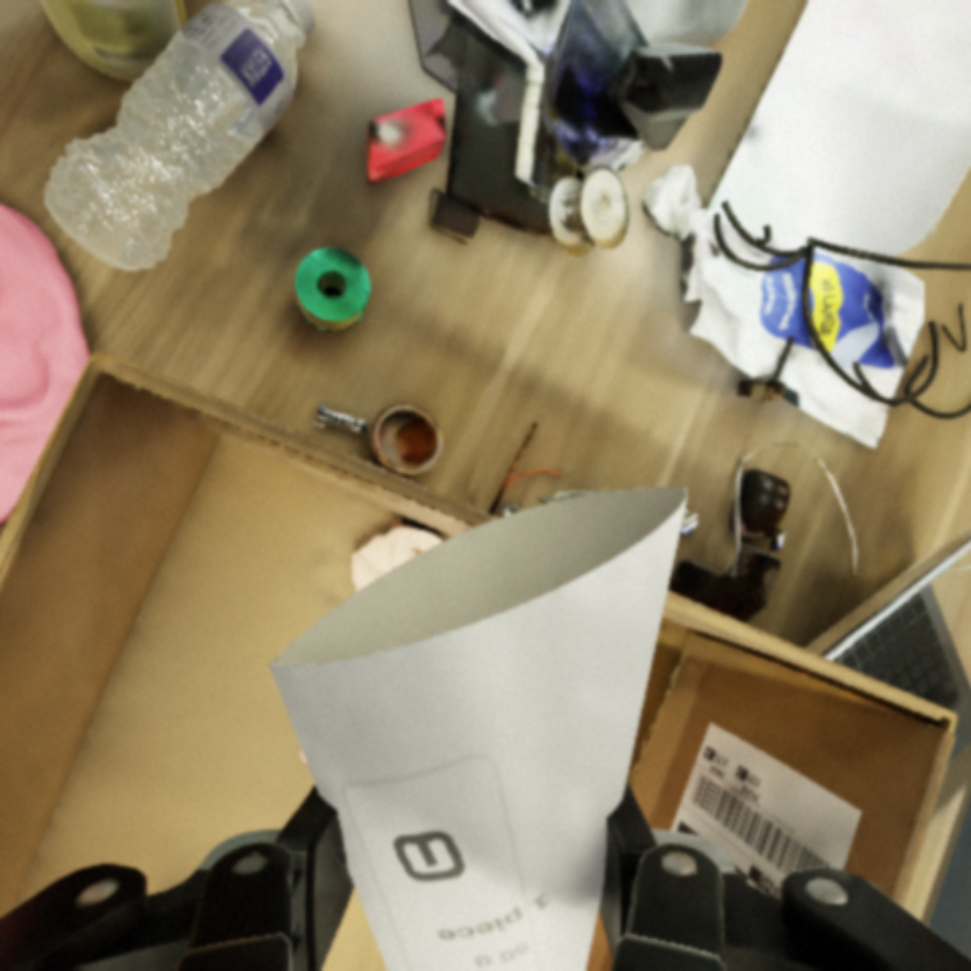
How far is the plastic water bottle at (174, 142) from my fingertips (centimeters)? A rough figure will do. Answer in JSON. -> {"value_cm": 39}
How far is the white spool at (597, 207) from my fingertips (centimeters)? A rough figure will do. Answer in JSON. -> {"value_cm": 42}
How far is the red box at (389, 138) from my fingertips (centimeters)? A rough figure will do. Answer in JSON. -> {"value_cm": 43}
